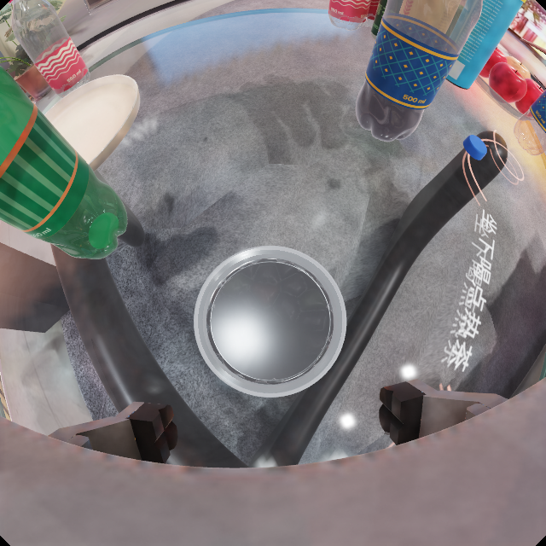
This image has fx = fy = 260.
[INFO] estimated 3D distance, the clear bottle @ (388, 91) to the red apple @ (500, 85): 12.2 in
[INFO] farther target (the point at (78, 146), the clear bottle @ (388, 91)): The point at (78, 146)
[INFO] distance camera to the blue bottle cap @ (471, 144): 8.3 in
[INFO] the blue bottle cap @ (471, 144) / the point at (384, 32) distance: 6.9 in
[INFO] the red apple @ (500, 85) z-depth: 8.6 in
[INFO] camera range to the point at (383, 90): 6.3 in
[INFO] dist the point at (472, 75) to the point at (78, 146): 21.4 in
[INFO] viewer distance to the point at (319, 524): 0.8 in
